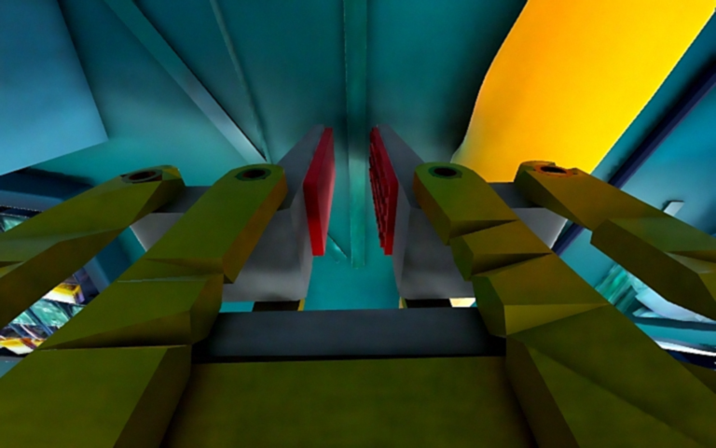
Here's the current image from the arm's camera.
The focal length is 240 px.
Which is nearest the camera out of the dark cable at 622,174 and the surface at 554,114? The surface at 554,114.
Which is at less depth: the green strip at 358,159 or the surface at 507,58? The surface at 507,58.
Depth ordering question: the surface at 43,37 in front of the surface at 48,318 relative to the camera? Yes.
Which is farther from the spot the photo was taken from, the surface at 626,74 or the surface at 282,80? The surface at 282,80.
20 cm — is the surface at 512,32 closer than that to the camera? Yes.
